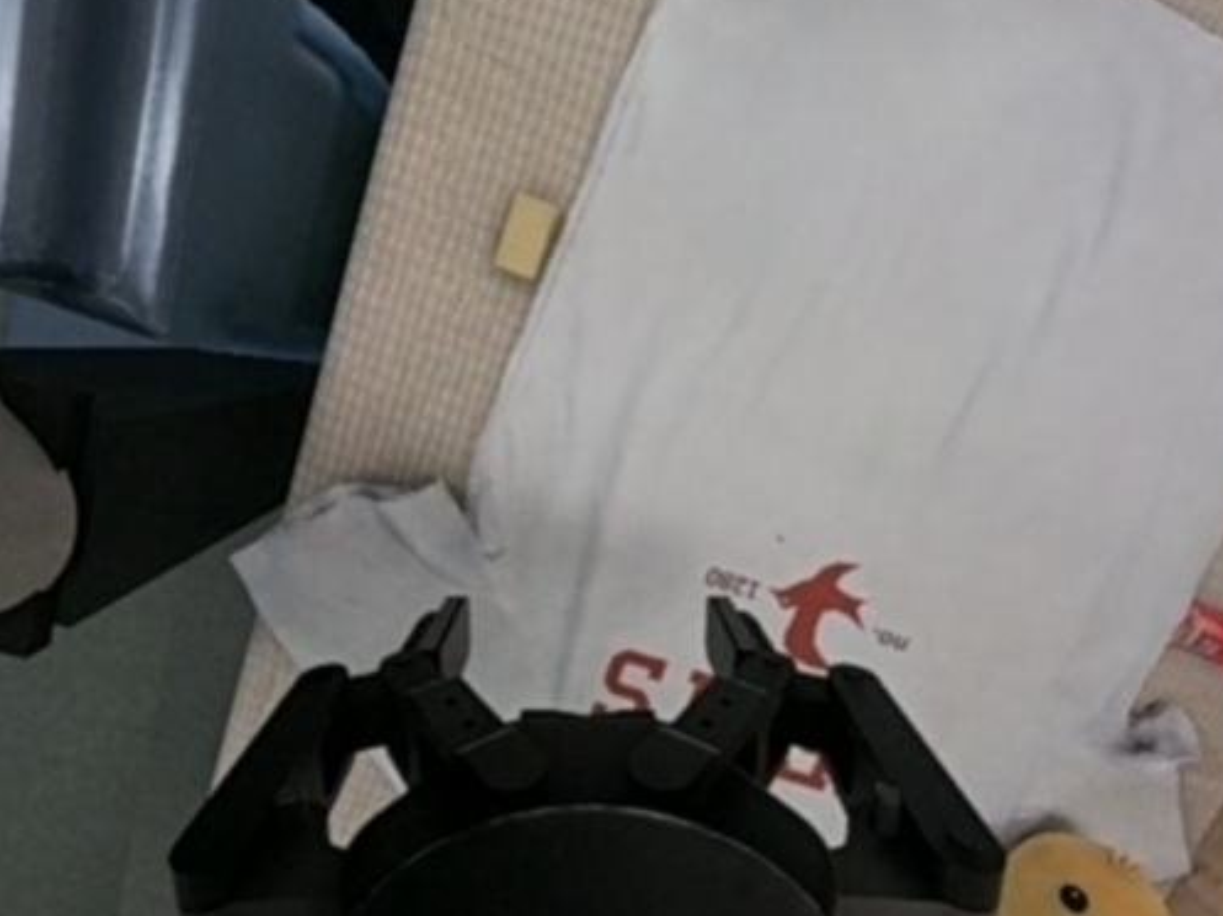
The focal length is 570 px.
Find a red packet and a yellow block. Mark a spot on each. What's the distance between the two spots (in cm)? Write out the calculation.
Red packet: at (1214, 643), depth ~ 39.3 cm
Yellow block: at (537, 220), depth ~ 31.8 cm
Offset in the image plane ~ 52.8 cm
Depth offset = 39.3 - 31.8 = 7.5 cm
Distance = sqrt(offset in the image plane**2 + depth offset**2) = sqrt(52.8**2 + 7.5**2) = 53.3 cm
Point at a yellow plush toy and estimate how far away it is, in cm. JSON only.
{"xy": [1071, 895], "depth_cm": 36.1}
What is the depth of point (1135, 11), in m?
0.32
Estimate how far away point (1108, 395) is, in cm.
36.2
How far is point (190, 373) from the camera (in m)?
0.52
